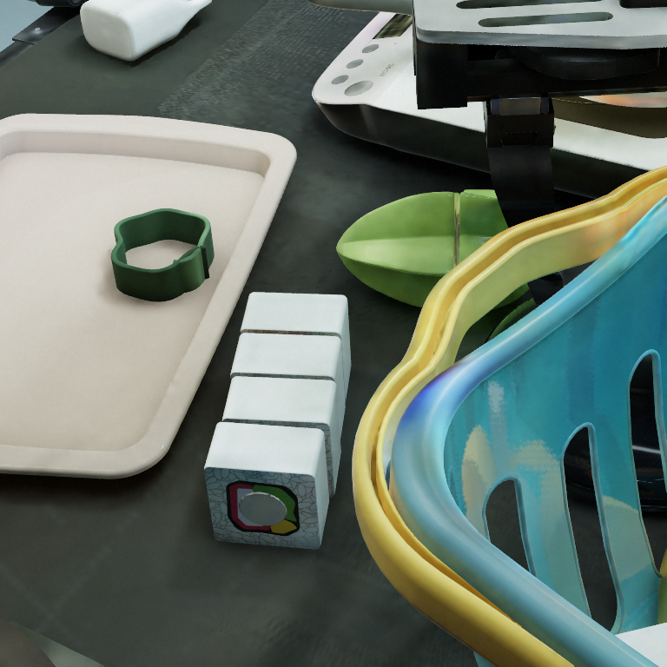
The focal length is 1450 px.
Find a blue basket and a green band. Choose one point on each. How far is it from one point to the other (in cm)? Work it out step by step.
Blue basket: at (438, 530), depth ≈ 31.2 cm
Green band: at (157, 285), depth ≈ 57.8 cm
Difference in the image plane ≈ 9.5 cm
Depth difference = 57.8 - 31.2 = 26.6 cm
Distance = √(difference in the image plane² + depth difference²) = √(9.5² + 26.6²) = 28.2 cm
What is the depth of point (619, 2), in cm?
43.2
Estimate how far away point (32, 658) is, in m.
0.312
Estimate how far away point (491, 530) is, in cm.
48.1
